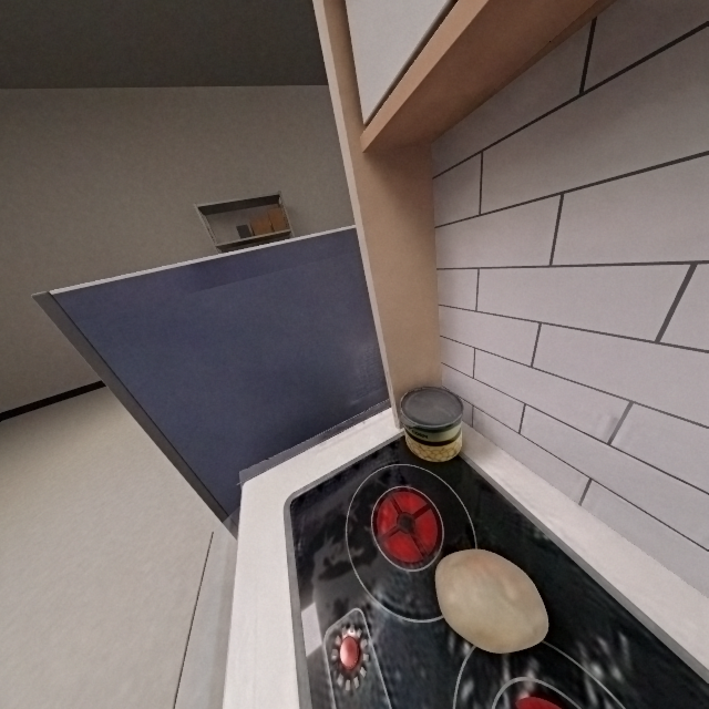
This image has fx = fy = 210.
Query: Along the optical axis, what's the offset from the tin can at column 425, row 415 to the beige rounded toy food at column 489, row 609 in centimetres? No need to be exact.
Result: -11cm
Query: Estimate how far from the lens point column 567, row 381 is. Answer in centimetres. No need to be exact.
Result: 14cm
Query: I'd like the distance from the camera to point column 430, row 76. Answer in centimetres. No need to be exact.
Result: 10cm
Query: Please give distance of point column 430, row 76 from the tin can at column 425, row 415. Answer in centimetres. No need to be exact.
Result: 23cm
